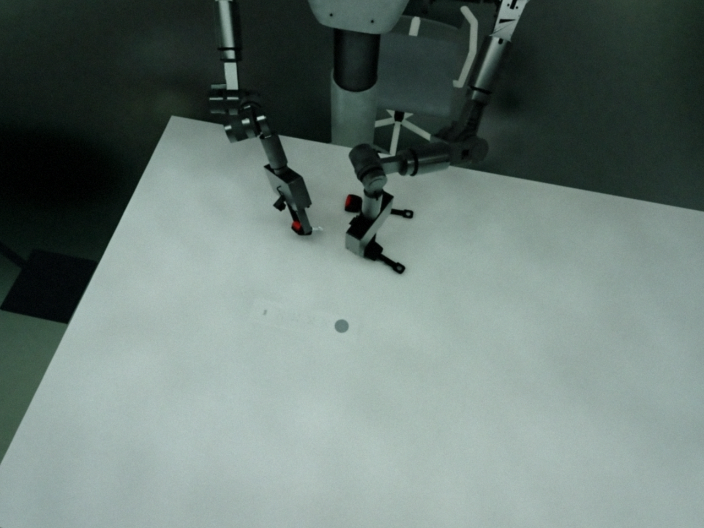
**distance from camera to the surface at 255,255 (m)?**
about 1.39 meters

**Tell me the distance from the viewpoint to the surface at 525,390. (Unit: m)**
about 1.24 meters

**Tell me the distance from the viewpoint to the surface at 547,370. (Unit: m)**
about 1.27 meters

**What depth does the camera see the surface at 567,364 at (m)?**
about 1.28 meters

